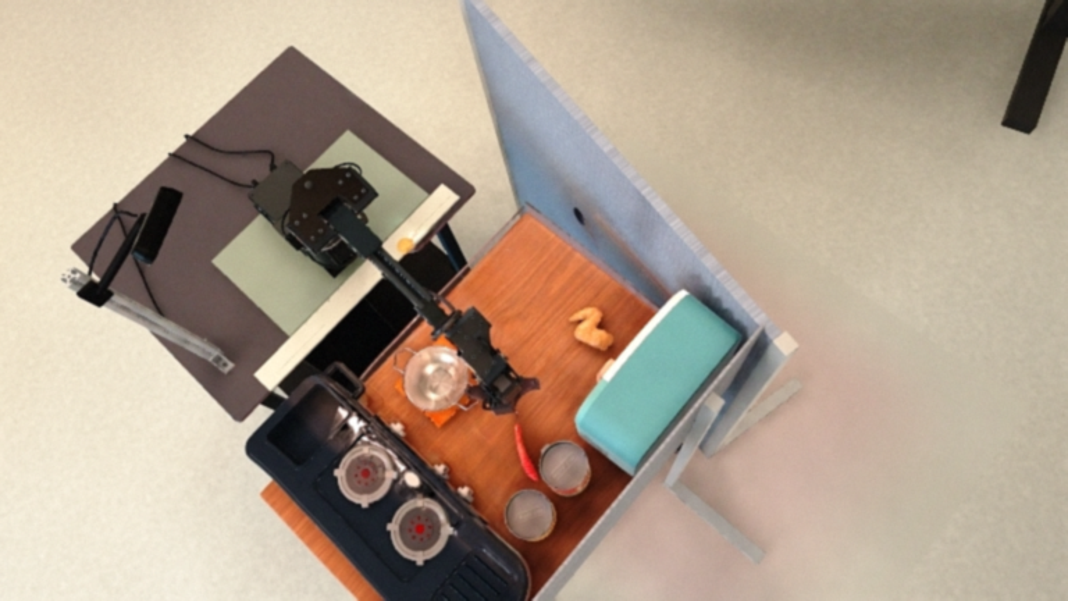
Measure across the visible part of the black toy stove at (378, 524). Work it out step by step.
Physical size: about 17.8 cm
Opposite edges: (344, 557), (442, 464)
Size in the image = sqrt((442 - 344)^2 + (557 - 464)^2) = 135 px
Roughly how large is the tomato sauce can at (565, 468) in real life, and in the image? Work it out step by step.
Physical size: about 7.7 cm
Opposite edges: (565, 441), (565, 496)
Size in the image = 496 - 441 = 55 px
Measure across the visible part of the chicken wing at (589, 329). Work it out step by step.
Physical size: about 6.7 cm
Opposite edges: (581, 310), (599, 349)
Size in the image = sqrt((599 - 581)^2 + (349 - 310)^2) = 43 px
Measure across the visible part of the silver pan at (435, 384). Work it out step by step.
Physical size: about 9.8 cm
Opposite edges: (401, 382), (468, 376)
Size in the image = sqrt((468 - 401)^2 + (382 - 376)^2) = 67 px
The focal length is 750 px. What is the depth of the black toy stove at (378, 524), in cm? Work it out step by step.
Depth = focal length * physical size / size in the image = 750 * 17.8 / 135 = 98.9 cm
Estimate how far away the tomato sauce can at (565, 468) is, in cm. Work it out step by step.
Depth = focal length * physical size / size in the image = 750 * 7.7 / 55 = 105.0 cm
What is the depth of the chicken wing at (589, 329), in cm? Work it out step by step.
Depth = focal length * physical size / size in the image = 750 * 6.7 / 43 = 116.9 cm
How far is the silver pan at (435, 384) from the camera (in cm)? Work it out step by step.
Depth = focal length * physical size / size in the image = 750 * 9.8 / 67 = 109.7 cm
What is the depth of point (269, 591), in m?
1.719
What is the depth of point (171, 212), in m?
0.865
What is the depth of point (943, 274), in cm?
179.9
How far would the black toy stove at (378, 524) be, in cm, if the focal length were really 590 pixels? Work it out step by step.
Depth = focal length * physical size / size in the image = 590 * 17.8 / 135 = 77.8 cm
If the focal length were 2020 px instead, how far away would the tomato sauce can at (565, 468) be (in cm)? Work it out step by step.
Depth = focal length * physical size / size in the image = 2020 * 7.7 / 55 = 282.8 cm
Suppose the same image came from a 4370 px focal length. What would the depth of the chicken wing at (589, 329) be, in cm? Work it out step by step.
Depth = focal length * physical size / size in the image = 4370 * 6.7 / 43 = 680.9 cm
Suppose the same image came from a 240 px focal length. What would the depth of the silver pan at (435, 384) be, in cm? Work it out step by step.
Depth = focal length * physical size / size in the image = 240 * 9.8 / 67 = 35.1 cm
